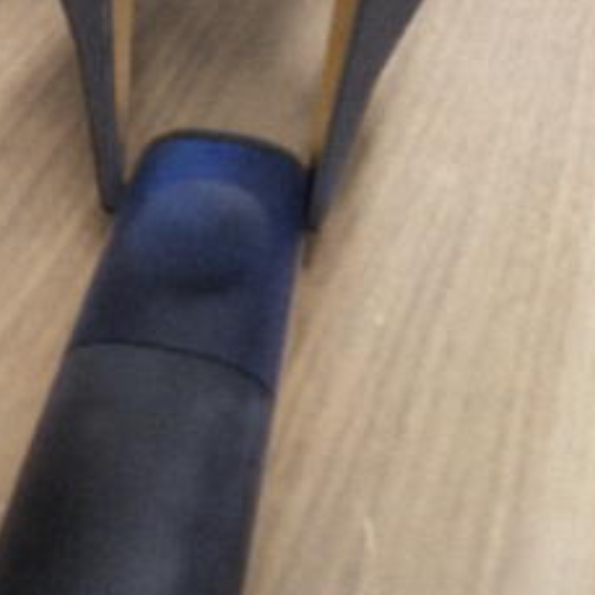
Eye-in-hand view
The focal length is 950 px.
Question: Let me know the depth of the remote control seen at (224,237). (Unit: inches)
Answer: about 7.5 inches

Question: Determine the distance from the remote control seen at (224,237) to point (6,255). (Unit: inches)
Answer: about 2.1 inches

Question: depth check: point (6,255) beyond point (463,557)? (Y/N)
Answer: Y

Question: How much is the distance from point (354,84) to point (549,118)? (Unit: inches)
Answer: about 4.0 inches

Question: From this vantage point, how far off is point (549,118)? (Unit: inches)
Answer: about 10.4 inches

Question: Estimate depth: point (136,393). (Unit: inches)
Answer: about 6.3 inches

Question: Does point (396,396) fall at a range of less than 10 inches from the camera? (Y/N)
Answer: Y

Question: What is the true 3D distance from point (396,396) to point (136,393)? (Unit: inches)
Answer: about 2.3 inches

